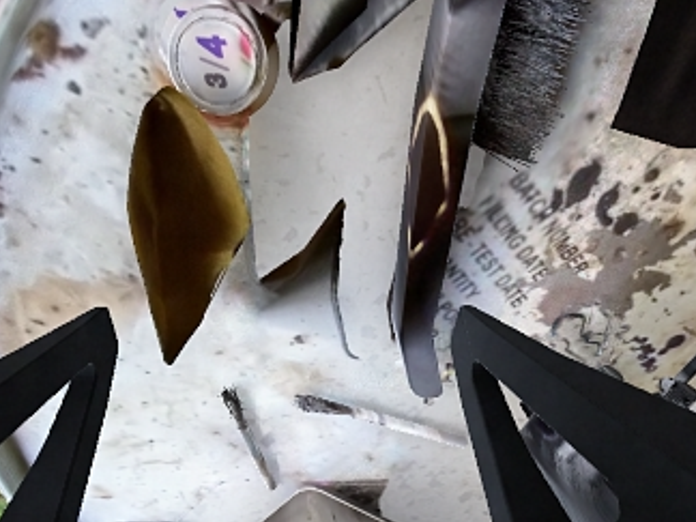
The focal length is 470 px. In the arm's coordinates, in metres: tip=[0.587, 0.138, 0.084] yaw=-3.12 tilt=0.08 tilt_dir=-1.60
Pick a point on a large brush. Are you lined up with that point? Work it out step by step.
Large brush: pixel (512, 5)
Spot straight below the gripper: (284, 211)
Error right in the picture ≈ 0.065 m
Error up in the picture ≈ 0.070 m
Picture right, in the arm's axes = (cos(yaw), sin(yaw)) = (cos(-3.12), sin(-3.12)) = (-1.000, -0.022)
Picture up, in the arm's axes = (-sin(yaw), cos(yaw)) = (0.022, -1.000)
Move = error right × picture right + error up × picture up = 0.065 × (-1.000, -0.022) + 0.070 × (0.022, -1.000) = (-0.063, -0.071) m
Target = tip + move = (0.587, 0.138) + (-0.063, -0.071) = (0.524, 0.067) m
Distance to move = √((-0.063)² + (-0.071)²) = 0.095 m
Lined up (within 0.02 m)? 0.095 ≥ 0.02, so no
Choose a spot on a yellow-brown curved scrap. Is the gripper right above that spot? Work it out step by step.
Yellow-brown curved scrap: pixel (175, 235)
Spot straight below the gripper: (284, 211)
Error right in the picture ≈ -0.040 m
Error up in the picture ≈ -0.002 m
Picture right, in the arm's axes = (cos(yaw), sin(yaw)) = (cos(-3.12), sin(-3.12)) = (-1.000, -0.022)
Picture up, in the arm's axes = (-sin(yaw), cos(yaw)) = (0.022, -1.000)
Move = error right × picture right + error up × picture up = -0.040 × (-1.000, -0.022) + (-0.002) × (0.022, -1.000) = (0.040, 0.003) m
Target = tip + move = (0.587, 0.138) + (0.040, 0.003) = (0.627, 0.141) m
Distance to move = √(0.040² + 0.003²) = 0.040 m
Lined up (within 0.02 m)? 0.040 ≥ 0.02, so no
